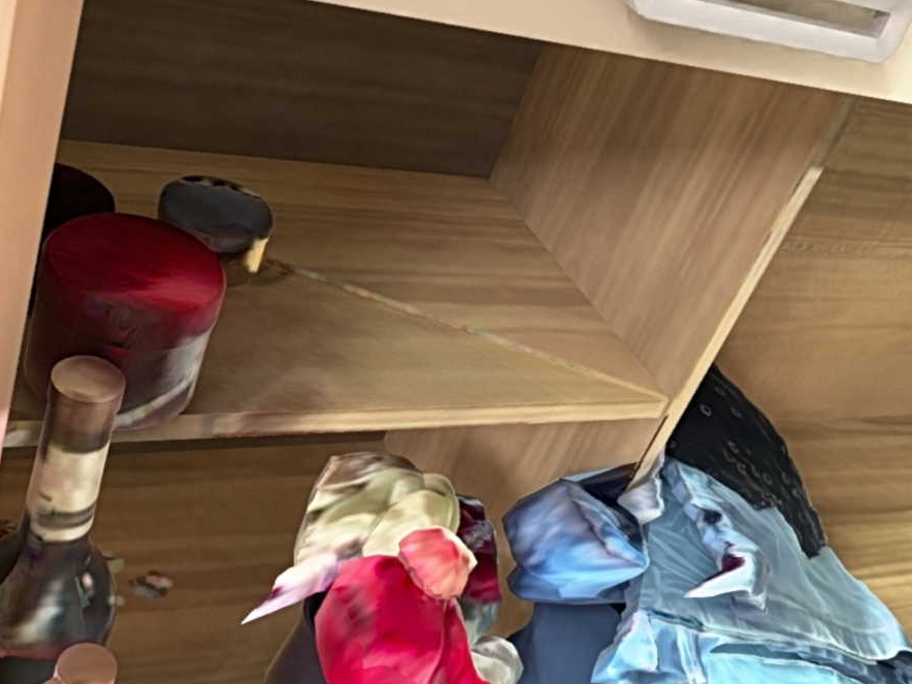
Query: Quick check: width of the blue garment at pixel column 568, row 514? [inches] A rough figure will do.
Result: about 3 inches
Query: Find the real distance, not the image one, between the light blue jeans at pixel column 704, row 531 and the blue garment at pixel column 568, row 514. [inches] A rough figure will do.
Result: about 3 inches
Query: Compute the depth of the light blue jeans at pixel column 704, row 531 in camera coordinates. [inches] A rough figure will do.
Result: about 26 inches
